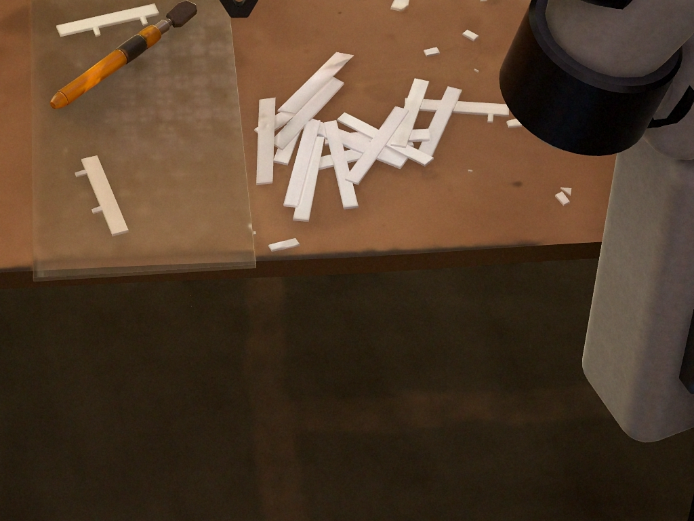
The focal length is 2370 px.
The real-world distance between the orange handled glass cutter at (129, 50) and the white strip at (101, 178) is approximately 14 cm.
Relative to the camera, the white strip at (101, 178) sits at a depth of 186 cm.
Between point (663, 0) and point (242, 95), the one more in the foreground is point (663, 0).
